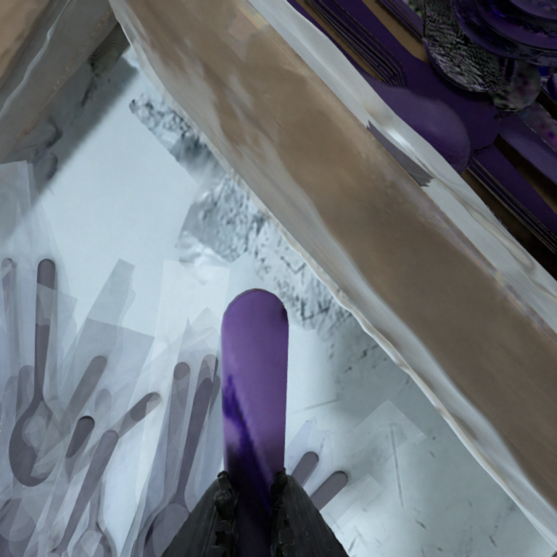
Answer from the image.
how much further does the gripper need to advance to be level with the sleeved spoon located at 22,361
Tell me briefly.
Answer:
The sleeved spoon located at 22,361: 21.8 cm.
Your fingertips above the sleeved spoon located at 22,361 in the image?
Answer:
No.
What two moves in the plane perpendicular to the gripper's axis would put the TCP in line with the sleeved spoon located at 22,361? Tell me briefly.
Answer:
Move 15.8 cm left and 8.5 cm down.
